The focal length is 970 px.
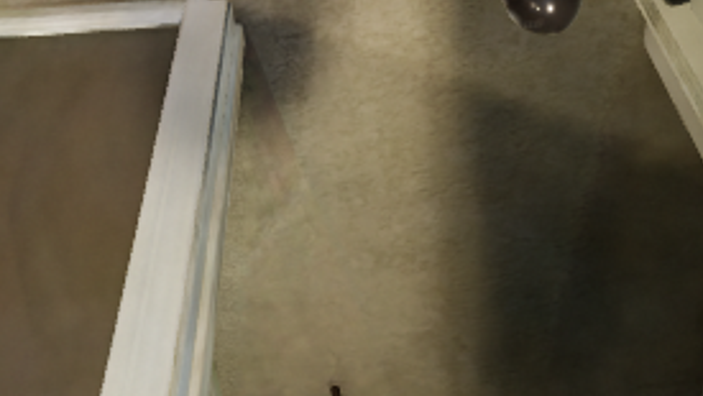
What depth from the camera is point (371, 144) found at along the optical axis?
1.56 meters

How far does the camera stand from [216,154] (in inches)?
45.35

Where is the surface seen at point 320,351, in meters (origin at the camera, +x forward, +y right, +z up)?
(1.863, -0.059, -0.295)

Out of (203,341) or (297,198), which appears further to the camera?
(297,198)

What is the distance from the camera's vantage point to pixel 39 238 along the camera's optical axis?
3.324ft

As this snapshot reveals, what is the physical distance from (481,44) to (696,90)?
519 millimetres

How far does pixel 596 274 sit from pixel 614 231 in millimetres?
105

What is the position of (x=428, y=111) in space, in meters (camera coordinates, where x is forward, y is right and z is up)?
(1.525, 0.121, 0.136)

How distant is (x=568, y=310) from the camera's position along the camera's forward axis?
71.35 inches

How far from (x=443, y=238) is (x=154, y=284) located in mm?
835

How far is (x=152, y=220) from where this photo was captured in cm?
100.5

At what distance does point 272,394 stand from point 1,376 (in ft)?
3.64

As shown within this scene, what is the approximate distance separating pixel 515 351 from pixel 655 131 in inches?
21.41

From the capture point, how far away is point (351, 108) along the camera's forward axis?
1518 millimetres

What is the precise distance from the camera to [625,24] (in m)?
1.44

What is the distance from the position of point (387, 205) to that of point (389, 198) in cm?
1.7

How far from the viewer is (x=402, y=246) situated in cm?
170.1

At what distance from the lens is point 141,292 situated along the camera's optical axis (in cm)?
92.4

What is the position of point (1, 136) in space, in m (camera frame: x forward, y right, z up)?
(1.168, -0.418, 0.073)
